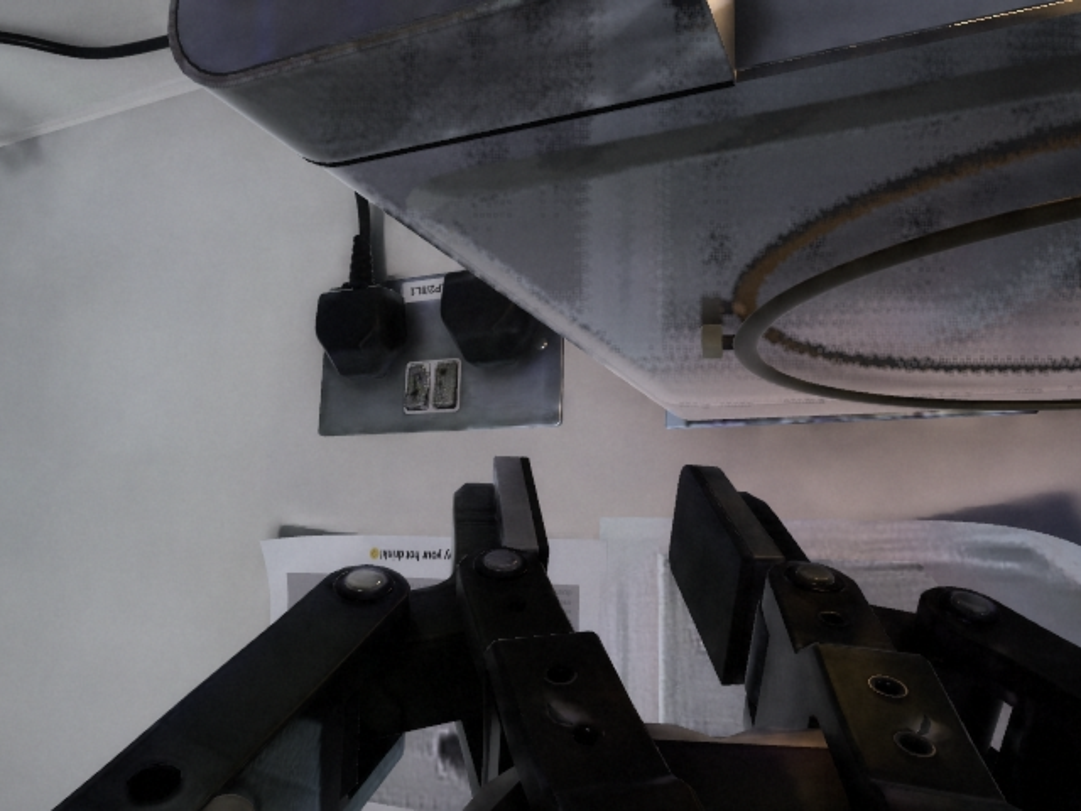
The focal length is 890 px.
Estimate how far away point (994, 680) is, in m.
0.11
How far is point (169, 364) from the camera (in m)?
0.57
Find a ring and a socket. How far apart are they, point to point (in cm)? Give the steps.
Ring: at (715, 348), depth ≈ 22.2 cm
Socket: at (510, 391), depth ≈ 44.9 cm
Gap across the image ≈ 3.8 cm
Depth gap = 44.9 - 22.2 = 22.7 cm
Distance = √(gap across the image² + depth gap²) = √(3.8² + 22.7²) = 23.0 cm
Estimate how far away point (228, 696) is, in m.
0.09
